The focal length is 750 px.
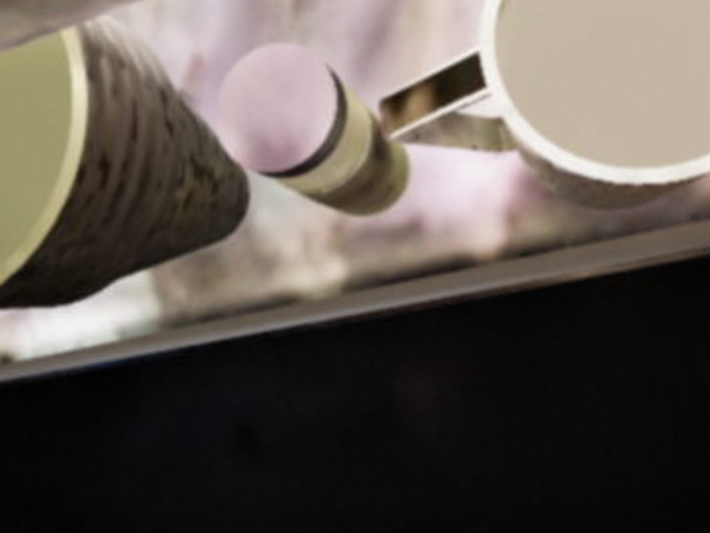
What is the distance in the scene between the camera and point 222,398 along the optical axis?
1.270 meters

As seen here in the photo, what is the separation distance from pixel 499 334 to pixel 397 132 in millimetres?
973

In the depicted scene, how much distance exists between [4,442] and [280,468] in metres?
0.553

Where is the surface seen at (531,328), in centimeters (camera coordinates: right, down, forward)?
(25.7, 8.9, 115.1)

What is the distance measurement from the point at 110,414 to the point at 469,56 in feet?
4.139

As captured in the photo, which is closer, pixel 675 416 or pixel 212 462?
pixel 675 416

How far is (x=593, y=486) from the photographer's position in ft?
3.696

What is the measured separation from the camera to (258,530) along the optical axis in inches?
49.13

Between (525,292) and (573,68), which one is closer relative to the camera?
(573,68)

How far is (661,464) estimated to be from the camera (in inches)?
43.54

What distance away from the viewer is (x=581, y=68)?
0.278 m

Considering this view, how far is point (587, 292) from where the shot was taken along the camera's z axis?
1.133m

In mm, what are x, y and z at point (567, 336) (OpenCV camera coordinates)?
(305, 98, 1139)

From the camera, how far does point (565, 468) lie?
1.136 metres

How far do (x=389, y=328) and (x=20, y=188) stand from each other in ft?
3.221

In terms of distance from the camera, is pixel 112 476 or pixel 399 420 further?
pixel 112 476

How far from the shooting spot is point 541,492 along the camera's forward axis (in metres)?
1.143
